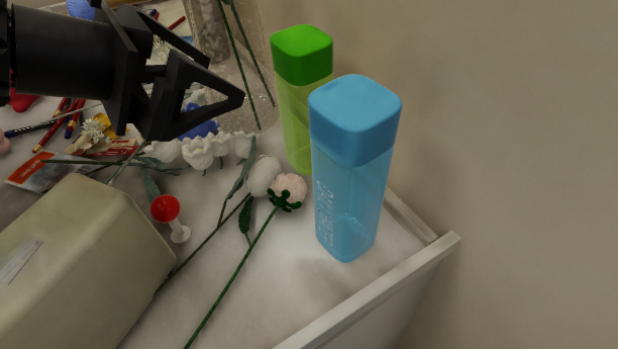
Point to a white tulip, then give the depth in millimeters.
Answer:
[251,174], 431 millimeters

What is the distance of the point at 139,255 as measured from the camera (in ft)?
1.047

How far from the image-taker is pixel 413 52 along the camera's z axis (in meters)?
0.314

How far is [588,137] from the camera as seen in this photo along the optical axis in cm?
22.0

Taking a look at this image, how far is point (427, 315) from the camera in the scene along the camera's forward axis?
1.718 ft

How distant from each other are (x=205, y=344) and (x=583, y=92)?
367mm

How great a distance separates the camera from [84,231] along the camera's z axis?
10.63 inches

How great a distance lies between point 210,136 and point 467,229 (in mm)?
340

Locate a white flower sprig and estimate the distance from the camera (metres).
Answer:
(90, 125), 0.512 metres

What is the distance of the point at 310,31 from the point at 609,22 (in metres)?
0.245

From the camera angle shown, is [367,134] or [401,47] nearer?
[367,134]

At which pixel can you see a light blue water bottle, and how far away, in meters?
(337, 212), 0.315 meters

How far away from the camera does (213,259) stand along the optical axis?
394 millimetres

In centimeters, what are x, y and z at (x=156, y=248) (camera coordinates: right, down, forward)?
(-15.2, 7.3, 34.0)

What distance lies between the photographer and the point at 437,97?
314mm

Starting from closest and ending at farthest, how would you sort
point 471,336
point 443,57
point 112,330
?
point 443,57
point 112,330
point 471,336

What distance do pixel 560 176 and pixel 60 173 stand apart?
1.899 feet

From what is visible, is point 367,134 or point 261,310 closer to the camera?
point 367,134

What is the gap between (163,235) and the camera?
0.418 metres

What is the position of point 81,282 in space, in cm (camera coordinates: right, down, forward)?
(-17.8, 8.5, 26.8)
